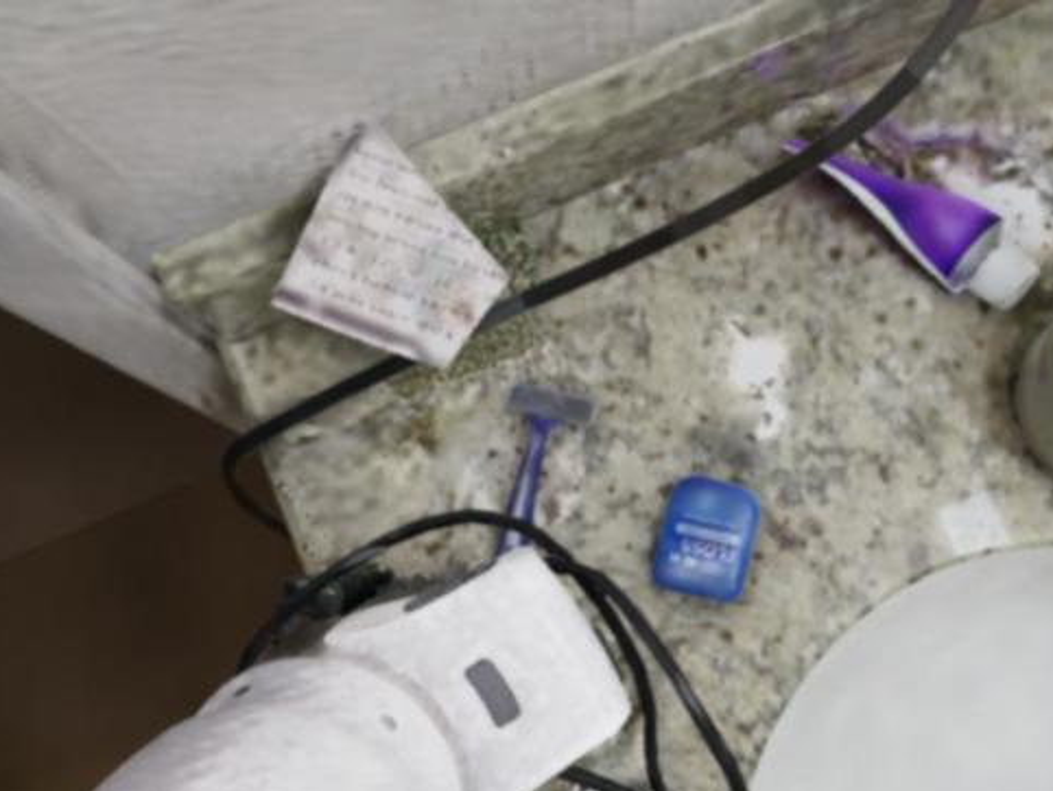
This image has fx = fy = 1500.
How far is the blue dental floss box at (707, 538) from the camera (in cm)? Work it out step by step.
True size ≈ 5.3 cm
Edge pixels: (693, 596), (722, 480)
Apparent size = sqrt((722 - 693)^2 + (596 - 480)^2) = 120 px
Depth = focal length * true size / apparent size = 1500 * 5.3 / 120 = 66.2 cm
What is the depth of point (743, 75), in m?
0.648
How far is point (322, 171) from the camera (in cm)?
62.5
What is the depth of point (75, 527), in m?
1.629
